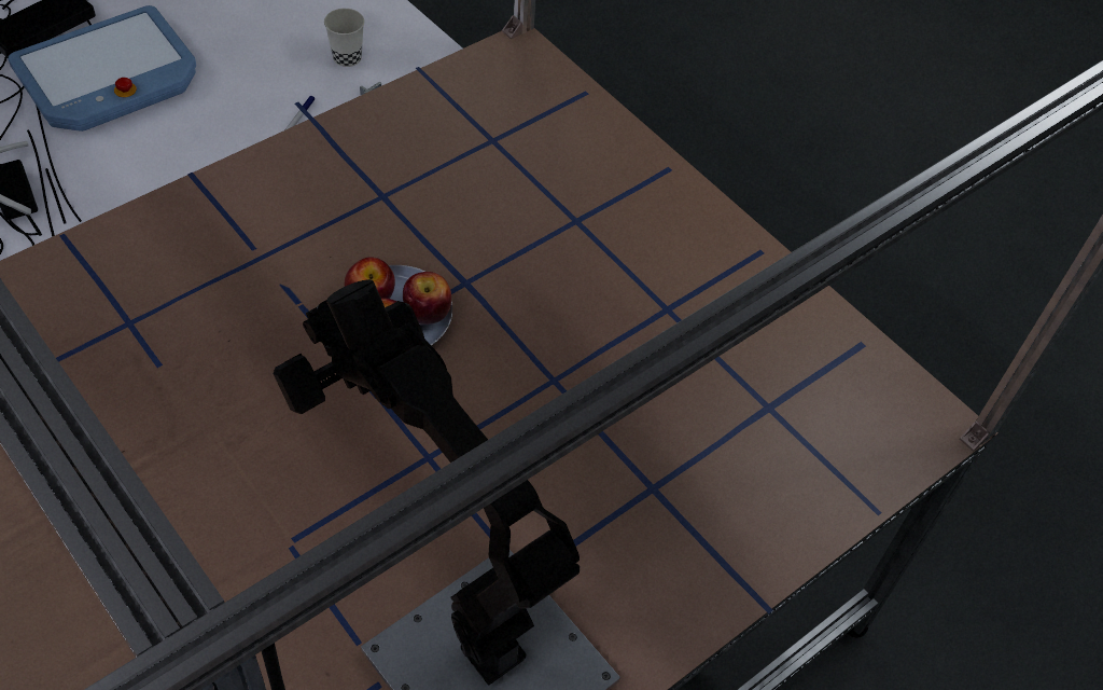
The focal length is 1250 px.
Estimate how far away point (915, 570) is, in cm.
264.6
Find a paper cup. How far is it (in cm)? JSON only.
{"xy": [341, 35], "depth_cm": 243.1}
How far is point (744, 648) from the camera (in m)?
2.518
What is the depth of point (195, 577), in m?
0.798
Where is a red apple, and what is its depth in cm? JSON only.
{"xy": [428, 306], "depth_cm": 195.4}
